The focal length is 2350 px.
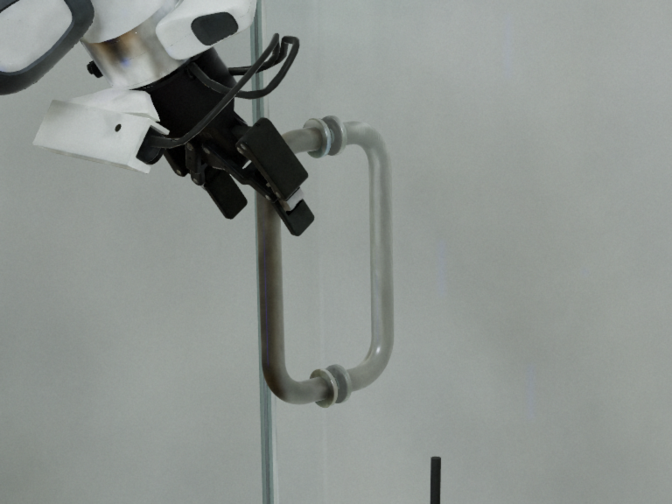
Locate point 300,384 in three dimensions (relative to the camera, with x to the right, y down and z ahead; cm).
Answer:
(-2.8, 10.5, 186.4)

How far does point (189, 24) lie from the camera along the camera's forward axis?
1688 mm

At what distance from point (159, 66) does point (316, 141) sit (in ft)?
0.597

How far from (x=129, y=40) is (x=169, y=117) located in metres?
0.073

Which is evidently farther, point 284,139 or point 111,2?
point 284,139

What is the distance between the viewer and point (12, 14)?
1629 mm

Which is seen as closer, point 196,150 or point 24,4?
point 24,4

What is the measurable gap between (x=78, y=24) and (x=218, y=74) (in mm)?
129

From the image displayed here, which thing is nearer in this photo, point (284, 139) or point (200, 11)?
point (200, 11)

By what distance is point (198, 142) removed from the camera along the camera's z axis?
5.840 feet

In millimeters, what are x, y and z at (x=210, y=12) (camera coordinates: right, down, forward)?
(-90, -171, 1684)

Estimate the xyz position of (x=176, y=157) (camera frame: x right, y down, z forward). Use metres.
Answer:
(-0.125, -0.074, 1.840)

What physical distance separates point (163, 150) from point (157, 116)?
0.025 m

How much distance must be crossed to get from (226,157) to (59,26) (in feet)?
0.598

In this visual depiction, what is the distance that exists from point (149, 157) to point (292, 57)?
0.126 m

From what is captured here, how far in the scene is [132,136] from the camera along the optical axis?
1.659 meters

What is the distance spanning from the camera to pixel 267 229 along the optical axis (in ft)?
5.964

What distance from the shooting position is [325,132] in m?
1.833

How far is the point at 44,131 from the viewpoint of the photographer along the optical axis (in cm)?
174.7

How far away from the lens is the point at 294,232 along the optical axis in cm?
178.2

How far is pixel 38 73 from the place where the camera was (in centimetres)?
166.3
